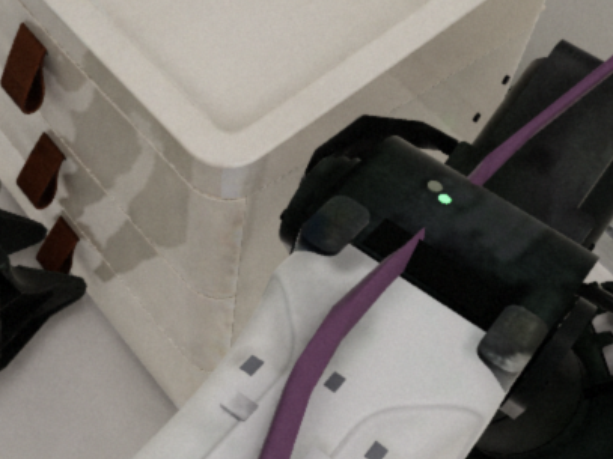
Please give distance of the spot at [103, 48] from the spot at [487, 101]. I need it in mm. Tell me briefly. Around 193mm, point to point.
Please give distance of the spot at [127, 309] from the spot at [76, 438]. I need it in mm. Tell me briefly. Around 85mm, point to point.
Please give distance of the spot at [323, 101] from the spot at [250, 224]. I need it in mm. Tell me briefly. Around 61mm, point to point.
